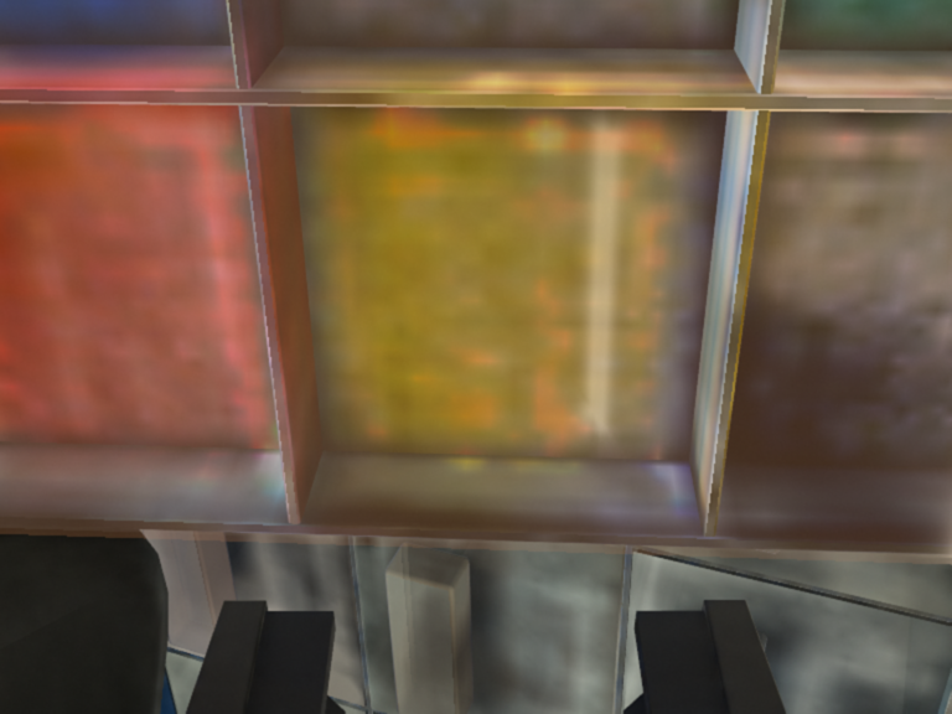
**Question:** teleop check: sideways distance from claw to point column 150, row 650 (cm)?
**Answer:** Roughly 4.5 cm left.

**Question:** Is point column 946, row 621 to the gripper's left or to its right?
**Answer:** Point column 946, row 621? right.

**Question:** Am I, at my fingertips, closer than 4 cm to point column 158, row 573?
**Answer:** nope

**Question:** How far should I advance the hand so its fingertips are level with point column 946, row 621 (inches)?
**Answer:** 1.2 in forward.

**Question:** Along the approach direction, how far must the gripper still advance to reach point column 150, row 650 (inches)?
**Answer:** 0.6 in ahead.

